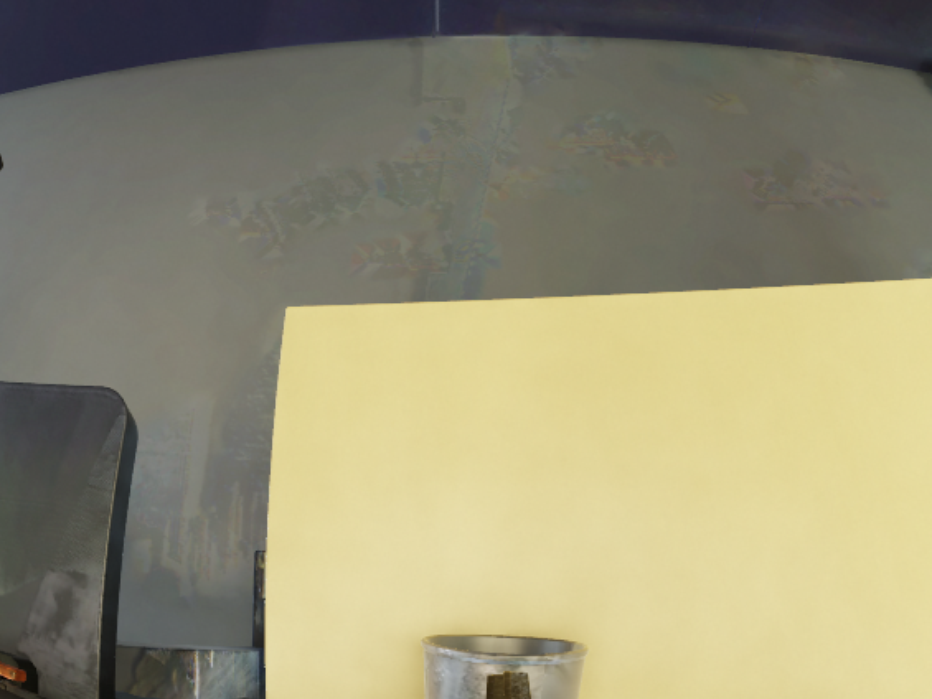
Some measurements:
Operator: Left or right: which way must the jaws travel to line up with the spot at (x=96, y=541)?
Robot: Going by the photo, left.
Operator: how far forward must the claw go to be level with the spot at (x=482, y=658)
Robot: That'd be 2.2 cm.
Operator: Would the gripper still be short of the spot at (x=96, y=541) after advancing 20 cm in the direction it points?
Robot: no
